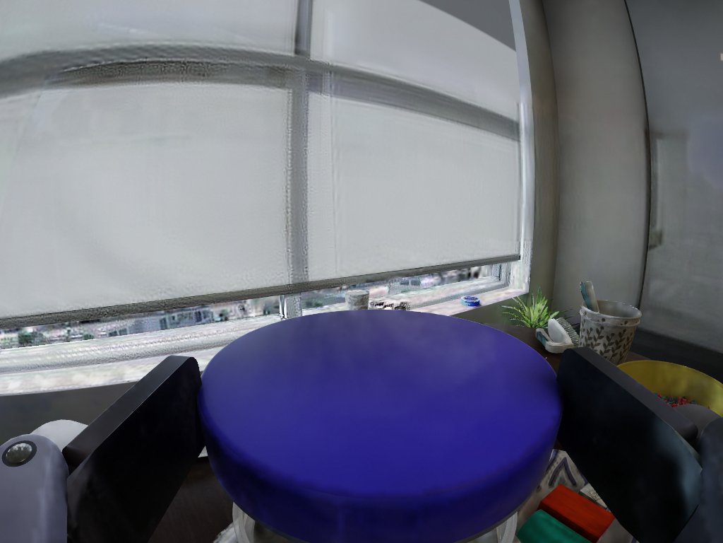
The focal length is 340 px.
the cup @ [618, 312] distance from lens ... 15 inches
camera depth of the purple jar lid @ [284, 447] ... 2 inches
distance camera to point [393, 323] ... 4 inches
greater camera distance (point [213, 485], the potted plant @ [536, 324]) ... the potted plant @ [536, 324]
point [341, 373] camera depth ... 3 inches
